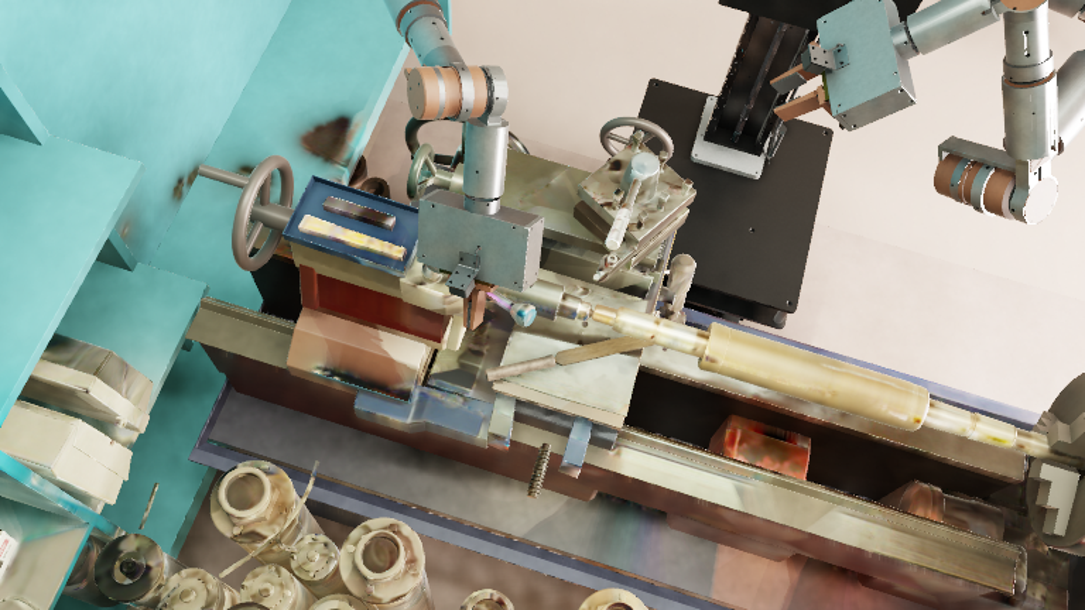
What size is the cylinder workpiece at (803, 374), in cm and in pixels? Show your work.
Physical size ≈ 30.0 cm
Edges: (707, 345), (926, 412)
Size in pixels = √((926 − 707)² + (412 − 345)²) = 229 px
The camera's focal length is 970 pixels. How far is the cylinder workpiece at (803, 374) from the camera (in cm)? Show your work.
Depth = focal length × physical size / size in pixels = 970 × 30.0 / 229 = 127.1 cm
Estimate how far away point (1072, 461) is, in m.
1.28
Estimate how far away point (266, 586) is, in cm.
158.4
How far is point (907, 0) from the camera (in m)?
1.43
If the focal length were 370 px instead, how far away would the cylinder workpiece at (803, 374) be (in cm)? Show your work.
Depth = focal length × physical size / size in pixels = 370 × 30.0 / 229 = 48.5 cm
